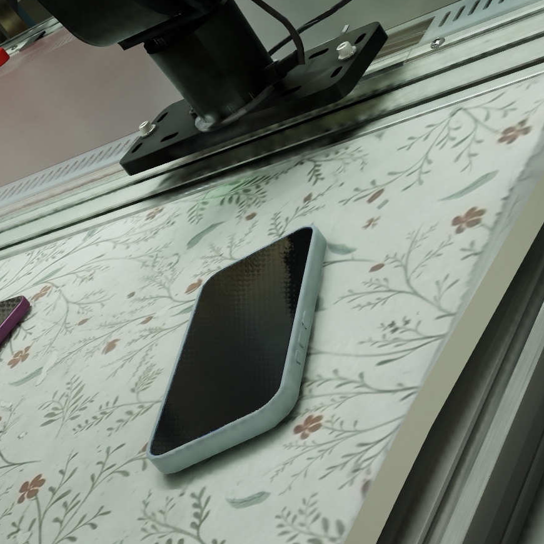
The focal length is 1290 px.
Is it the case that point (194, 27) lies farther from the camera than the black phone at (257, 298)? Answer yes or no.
Yes.
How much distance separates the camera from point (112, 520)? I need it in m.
Somewhere near 0.560 meters.
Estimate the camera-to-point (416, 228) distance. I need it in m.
That's 0.595 meters.
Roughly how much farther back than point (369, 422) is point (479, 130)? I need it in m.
Estimated 0.139 meters.
